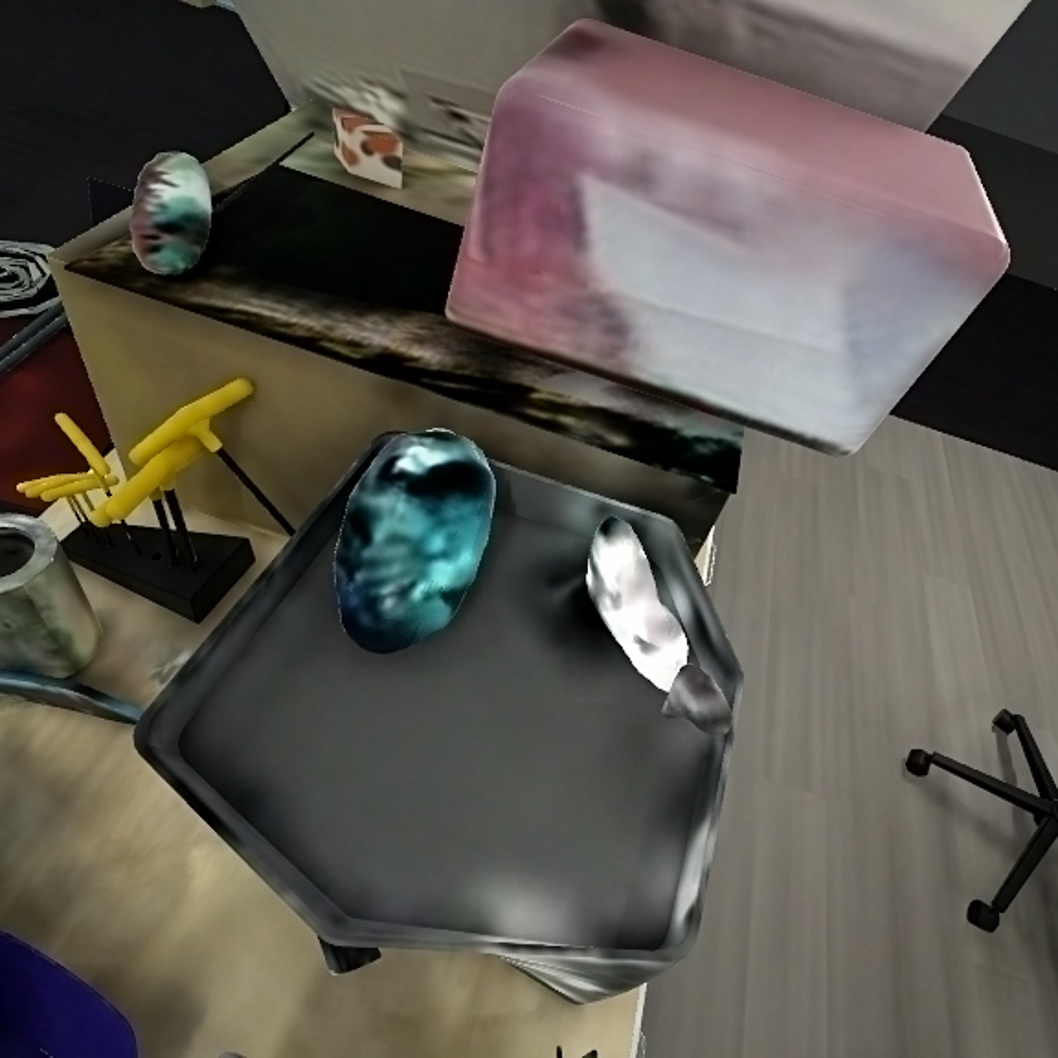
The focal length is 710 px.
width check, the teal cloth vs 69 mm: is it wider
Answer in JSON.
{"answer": true}
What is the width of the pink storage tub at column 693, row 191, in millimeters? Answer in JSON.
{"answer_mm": 421}
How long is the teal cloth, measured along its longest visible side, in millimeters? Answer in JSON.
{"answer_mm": 190}
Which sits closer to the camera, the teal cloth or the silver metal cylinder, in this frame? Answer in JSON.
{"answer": "teal cloth"}
